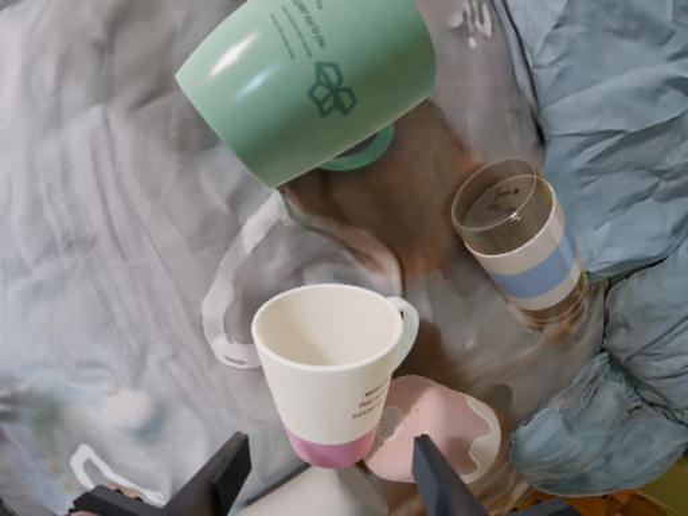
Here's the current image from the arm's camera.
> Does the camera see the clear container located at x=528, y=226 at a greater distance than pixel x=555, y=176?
no
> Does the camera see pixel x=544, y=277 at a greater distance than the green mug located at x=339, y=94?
yes
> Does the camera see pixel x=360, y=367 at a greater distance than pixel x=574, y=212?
no
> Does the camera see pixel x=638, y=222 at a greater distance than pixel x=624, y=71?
yes
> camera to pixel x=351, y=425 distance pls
roughly 15 cm
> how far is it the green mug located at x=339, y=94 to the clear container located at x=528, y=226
roughly 13 cm
